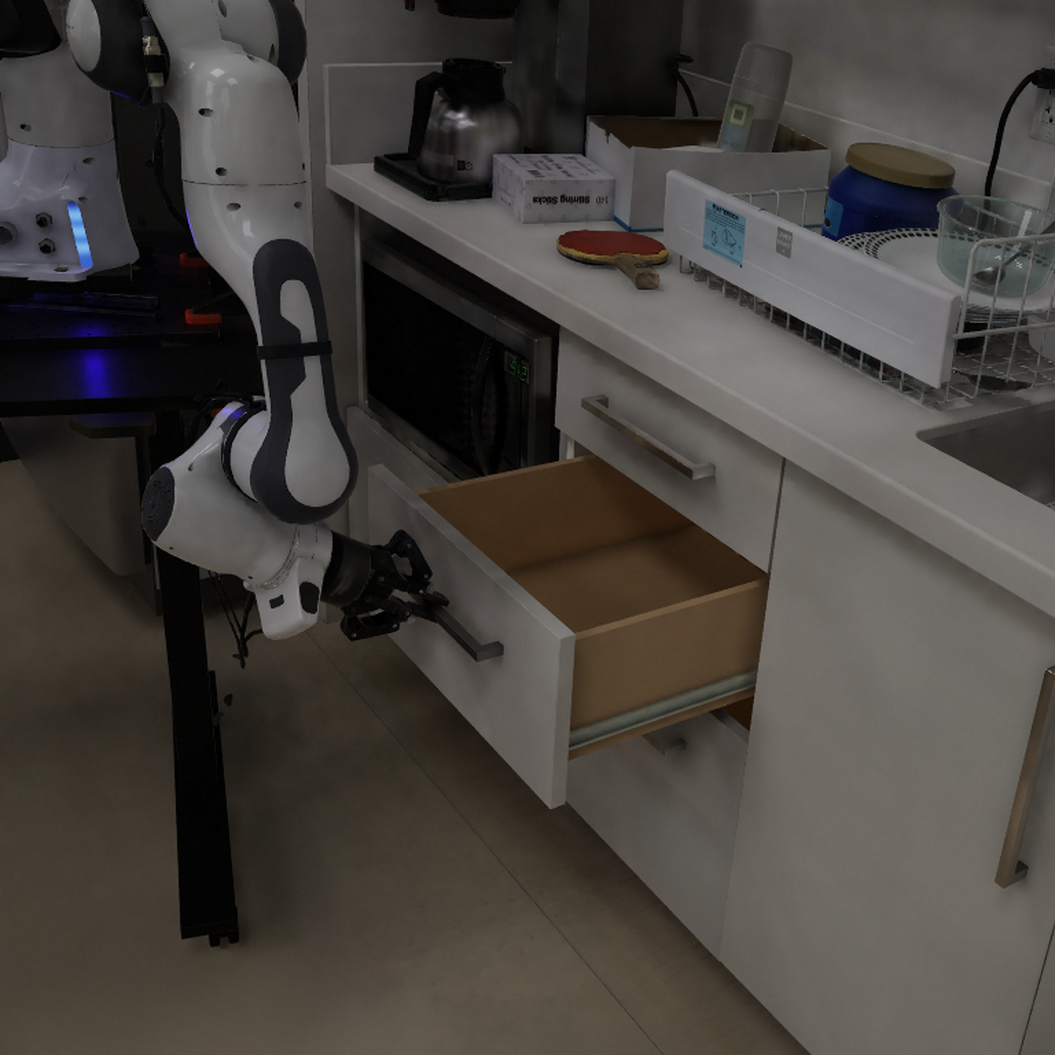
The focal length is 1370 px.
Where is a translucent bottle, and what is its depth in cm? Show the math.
Location: (771, 73)
Endpoints: (729, 94), (782, 107)
Apparent span = sqrt((782 - 729)^2 + (107 - 94)^2) = 55 px
Physical span: about 8.3 cm
Distance = focal length * physical span / apparent span = 1370 * 8.3 / 55 = 206.7 cm
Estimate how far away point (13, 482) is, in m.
2.975
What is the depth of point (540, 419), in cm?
189.1
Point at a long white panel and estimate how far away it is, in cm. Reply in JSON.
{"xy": [849, 289], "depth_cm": 150.2}
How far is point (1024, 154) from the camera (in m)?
1.876
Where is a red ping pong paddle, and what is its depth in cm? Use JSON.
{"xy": [629, 254], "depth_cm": 185.2}
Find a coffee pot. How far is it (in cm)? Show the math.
Location: (451, 149)
Endpoints: (412, 116), (524, 128)
Apparent span = sqrt((524 - 412)^2 + (128 - 116)^2) = 113 px
Physical span: about 17.8 cm
Distance = focal length * physical span / apparent span = 1370 * 17.8 / 113 = 215.8 cm
